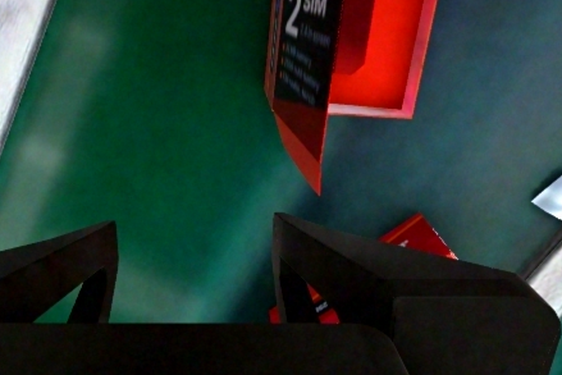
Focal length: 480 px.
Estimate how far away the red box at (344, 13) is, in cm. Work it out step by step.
Actual size ≈ 8.8 cm
Opposite edges: (271, 7), (432, 22)
Apparent size = sqrt((432 - 271)^2 + (22 - 7)^2) = 162 px
Distance = focal length * actual size / apparent size = 480 * 8.8 / 162 = 26.1 cm
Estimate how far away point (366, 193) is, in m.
0.351
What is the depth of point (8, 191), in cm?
35.4
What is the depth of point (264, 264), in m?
0.375
